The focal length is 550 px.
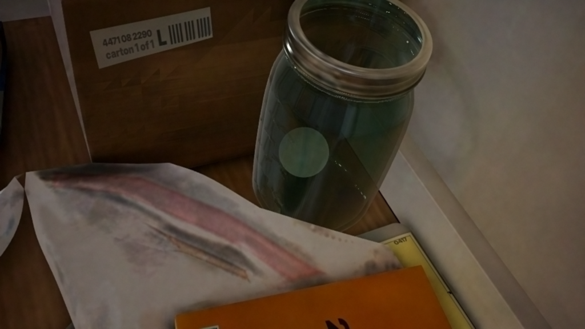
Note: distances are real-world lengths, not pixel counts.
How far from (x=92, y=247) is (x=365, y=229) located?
203 millimetres

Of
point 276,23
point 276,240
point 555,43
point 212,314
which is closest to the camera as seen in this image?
point 555,43

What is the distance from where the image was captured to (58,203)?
1.188 feet

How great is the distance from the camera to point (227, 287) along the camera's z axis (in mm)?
362

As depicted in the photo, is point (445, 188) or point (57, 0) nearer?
point (57, 0)

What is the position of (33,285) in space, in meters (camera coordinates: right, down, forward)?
(-0.170, 0.079, 0.360)

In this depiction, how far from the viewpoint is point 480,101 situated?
0.35 metres

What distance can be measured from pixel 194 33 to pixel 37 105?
0.20m

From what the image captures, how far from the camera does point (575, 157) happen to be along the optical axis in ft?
0.97

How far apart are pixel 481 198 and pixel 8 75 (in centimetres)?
40.1

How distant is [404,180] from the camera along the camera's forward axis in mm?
419

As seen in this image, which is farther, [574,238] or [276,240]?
[276,240]

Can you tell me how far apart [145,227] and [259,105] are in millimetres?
122

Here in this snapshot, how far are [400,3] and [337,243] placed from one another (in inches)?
6.54

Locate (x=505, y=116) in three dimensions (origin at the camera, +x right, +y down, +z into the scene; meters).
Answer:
(0.130, -0.030, 0.334)

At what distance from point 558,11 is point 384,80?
96 millimetres

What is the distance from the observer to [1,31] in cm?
47.3

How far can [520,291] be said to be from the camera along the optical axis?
0.35 metres

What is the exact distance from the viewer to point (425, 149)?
41.5 cm

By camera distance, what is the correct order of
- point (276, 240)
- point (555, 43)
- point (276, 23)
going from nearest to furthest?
point (555, 43)
point (276, 23)
point (276, 240)

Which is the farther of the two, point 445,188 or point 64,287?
point 445,188

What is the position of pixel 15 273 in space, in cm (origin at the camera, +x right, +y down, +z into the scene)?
(-18.4, 7.2, 36.3)

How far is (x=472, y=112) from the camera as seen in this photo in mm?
360
